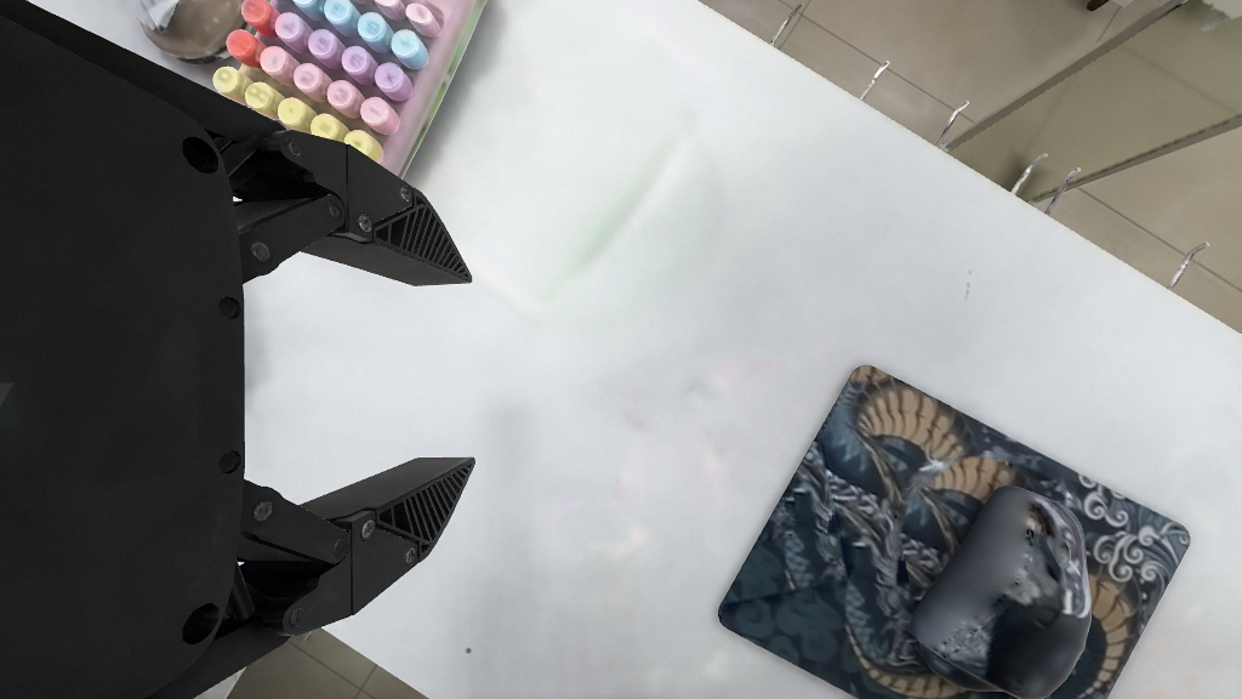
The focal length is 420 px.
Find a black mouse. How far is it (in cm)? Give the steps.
Pixel: (992, 623)
Edge pixels: (961, 687), (1075, 516)
Apparent size = √((1075 − 961)² + (687 − 516)²) = 206 px
Actual size ≈ 11.9 cm
Depth = focal length × actual size ÷ apparent size = 420 × 11.9 ÷ 206 = 24.3 cm
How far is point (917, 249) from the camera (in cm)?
26.3
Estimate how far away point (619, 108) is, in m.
0.267
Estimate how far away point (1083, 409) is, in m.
0.260
